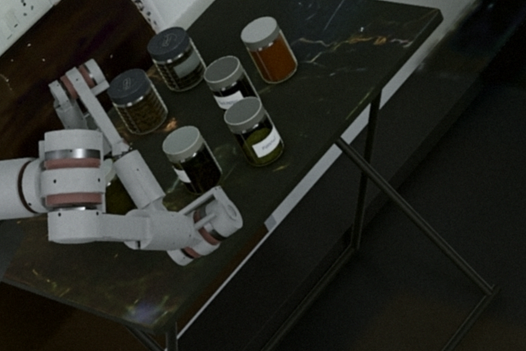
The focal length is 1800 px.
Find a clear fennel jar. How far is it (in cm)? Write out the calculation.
Pixel: (255, 148)
Endpoints: (241, 150), (276, 131)
Size in the image = sqrt((276 - 241)^2 + (150 - 131)^2) = 40 px
Real size ≈ 7.6 cm
Distance = focal length * real size / size in the image = 1800 * 7.6 / 40 = 342.0 cm
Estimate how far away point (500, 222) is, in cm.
419.6
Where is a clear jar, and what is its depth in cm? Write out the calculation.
Pixel: (173, 72)
Endpoints: (163, 78), (200, 56)
Size in the image = sqrt((200 - 163)^2 + (78 - 56)^2) = 43 px
Real size ≈ 8.9 cm
Distance = focal length * real size / size in the image = 1800 * 8.9 / 43 = 372.6 cm
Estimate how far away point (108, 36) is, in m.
3.99
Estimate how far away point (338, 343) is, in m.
4.13
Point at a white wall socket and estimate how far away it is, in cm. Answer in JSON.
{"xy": [25, 3], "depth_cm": 379.9}
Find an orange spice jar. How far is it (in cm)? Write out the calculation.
Pixel: (271, 65)
Endpoints: (257, 68), (291, 50)
Size in the image = sqrt((291 - 257)^2 + (68 - 50)^2) = 38 px
Real size ≈ 7.6 cm
Distance = focal length * real size / size in the image = 1800 * 7.6 / 38 = 360.0 cm
